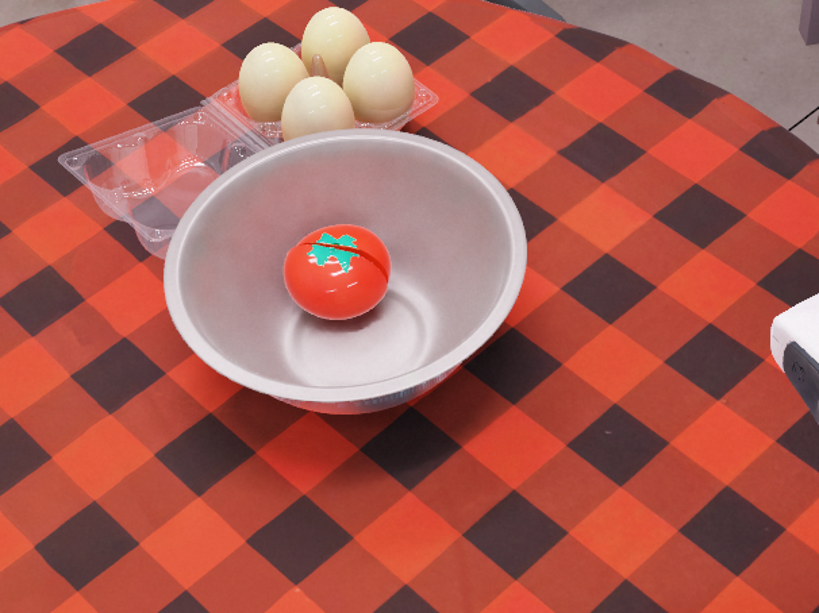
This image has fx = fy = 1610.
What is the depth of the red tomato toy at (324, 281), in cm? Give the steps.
Physical size: about 5.8 cm
Edges: (283, 271), (382, 297)
Size in pixels = sqrt((382 - 283)^2 + (297 - 271)^2) = 102 px
Depth = focal length * physical size / size in pixels = 1610 * 5.8 / 102 = 91.5 cm
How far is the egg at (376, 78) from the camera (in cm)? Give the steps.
Physical size: about 4.9 cm
Edges: (364, 46), (392, 120)
Size in pixels = sqrt((392 - 364)^2 + (120 - 46)^2) = 79 px
Depth = focal length * physical size / size in pixels = 1610 * 4.9 / 79 = 99.9 cm
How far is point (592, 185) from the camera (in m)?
1.003
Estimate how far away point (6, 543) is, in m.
0.859
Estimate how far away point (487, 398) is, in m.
0.903
